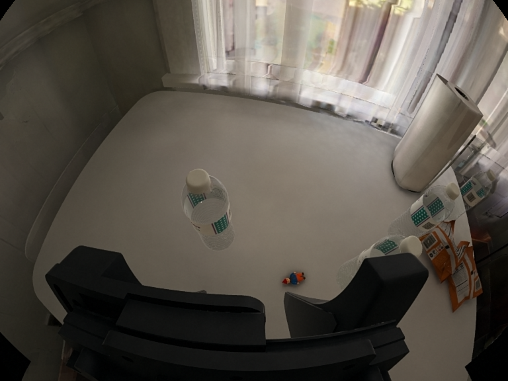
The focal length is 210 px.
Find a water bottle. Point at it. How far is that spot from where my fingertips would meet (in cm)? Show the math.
Where the fingertips would meet: at (245, 296), depth ≈ 14.7 cm
Water bottle: at (211, 223), depth ≈ 26.5 cm
Ahead = object depth - fingertip depth = 26.5 - 14.7 = 11.8 cm
Right of the fingertips ≈ -4.9 cm
Down from the fingertips ≈ -3.9 cm
Straight-line distance = √(ahead² + right² + down²) = √(11.8² + (-4.9)² + (-3.9)²) = 13.4 cm
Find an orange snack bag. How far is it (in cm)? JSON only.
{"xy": [448, 260], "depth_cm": 31.7}
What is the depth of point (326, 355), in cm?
2.5
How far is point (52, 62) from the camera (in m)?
0.436
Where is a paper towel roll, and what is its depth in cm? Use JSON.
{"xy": [421, 140], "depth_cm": 35.9}
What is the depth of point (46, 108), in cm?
49.5
